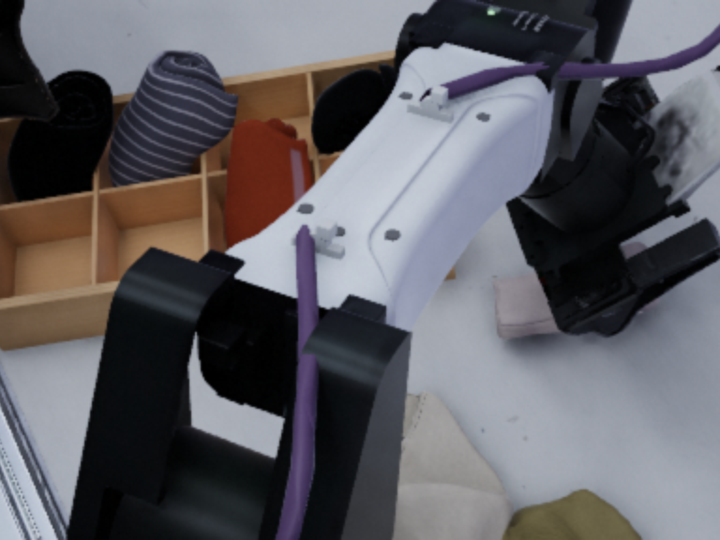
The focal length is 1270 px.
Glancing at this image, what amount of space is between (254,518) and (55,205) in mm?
502

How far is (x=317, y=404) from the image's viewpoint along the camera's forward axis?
1.216 feet

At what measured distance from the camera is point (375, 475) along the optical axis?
0.391 metres

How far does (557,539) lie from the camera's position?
28.02 inches

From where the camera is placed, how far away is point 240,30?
96.6 cm

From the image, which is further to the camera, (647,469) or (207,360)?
(647,469)

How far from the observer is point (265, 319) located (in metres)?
0.403

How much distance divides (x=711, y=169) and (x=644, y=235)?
17.9cm

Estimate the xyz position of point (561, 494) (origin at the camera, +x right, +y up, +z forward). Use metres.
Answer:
(0.119, -0.133, 0.747)

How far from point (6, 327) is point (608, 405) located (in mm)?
389

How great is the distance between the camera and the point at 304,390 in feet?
1.182

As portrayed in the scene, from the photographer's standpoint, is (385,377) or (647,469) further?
(647,469)

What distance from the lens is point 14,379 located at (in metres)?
0.845

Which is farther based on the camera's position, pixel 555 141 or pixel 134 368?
pixel 555 141

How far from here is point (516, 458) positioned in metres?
0.762

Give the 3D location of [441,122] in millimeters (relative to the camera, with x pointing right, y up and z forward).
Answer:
(31, 55, 475)

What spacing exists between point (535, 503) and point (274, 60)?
1.289 feet
